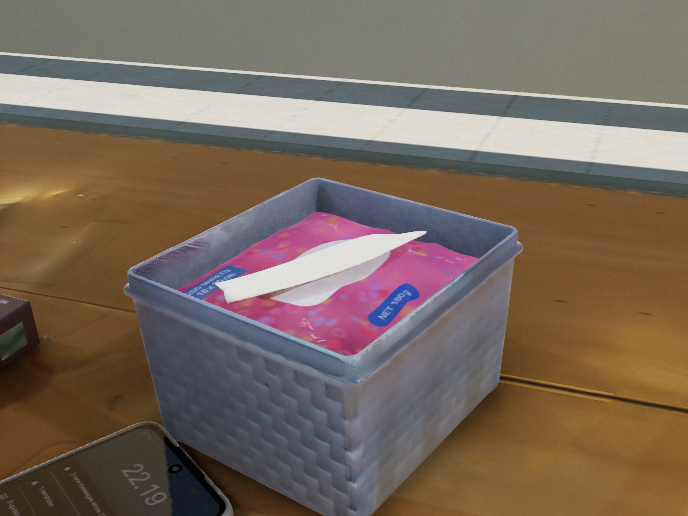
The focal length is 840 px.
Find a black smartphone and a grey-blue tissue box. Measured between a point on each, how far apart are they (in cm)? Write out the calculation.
Black smartphone: pixel (157, 497), depth ~ 34.3 cm
Grey-blue tissue box: pixel (226, 373), depth ~ 34.1 cm
Offset in the image plane ~ 5.8 cm
Depth offset = 34.3 - 34.1 = 0.2 cm
Distance = sqrt(offset in the image plane**2 + depth offset**2) = sqrt(5.8**2 + 0.2**2) = 5.8 cm
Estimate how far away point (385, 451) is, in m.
0.338
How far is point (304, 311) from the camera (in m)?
0.350
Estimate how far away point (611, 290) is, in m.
0.510
